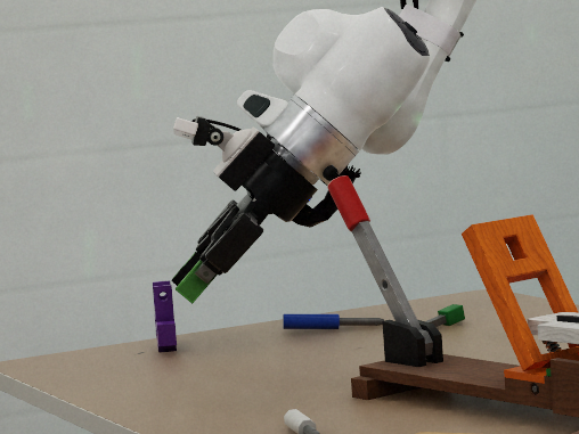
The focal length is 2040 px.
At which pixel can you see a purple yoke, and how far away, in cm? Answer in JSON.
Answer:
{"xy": [163, 320], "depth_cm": 205.2}

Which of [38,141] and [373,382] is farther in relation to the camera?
[38,141]

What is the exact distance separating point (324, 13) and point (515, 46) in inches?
58.59

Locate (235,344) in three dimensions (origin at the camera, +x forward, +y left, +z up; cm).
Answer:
(207.1, 5.5, -12.9)

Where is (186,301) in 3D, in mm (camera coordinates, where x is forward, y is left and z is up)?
(3320, 167, -137)

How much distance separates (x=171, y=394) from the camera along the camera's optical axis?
6.018 ft

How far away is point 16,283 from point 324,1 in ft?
2.276

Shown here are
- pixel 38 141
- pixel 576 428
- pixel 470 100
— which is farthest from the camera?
pixel 470 100

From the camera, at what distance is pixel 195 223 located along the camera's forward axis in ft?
10.884

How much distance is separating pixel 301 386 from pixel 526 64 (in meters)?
1.833

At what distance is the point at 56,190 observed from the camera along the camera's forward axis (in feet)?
10.544

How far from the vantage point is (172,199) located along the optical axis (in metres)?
3.298

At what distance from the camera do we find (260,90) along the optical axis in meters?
3.350

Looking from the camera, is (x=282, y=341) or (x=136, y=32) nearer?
(x=282, y=341)

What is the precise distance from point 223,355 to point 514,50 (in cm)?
166.3

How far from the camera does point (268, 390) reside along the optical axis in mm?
1821

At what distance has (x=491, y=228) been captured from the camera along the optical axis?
1.635m

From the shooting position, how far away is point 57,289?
10.584 feet
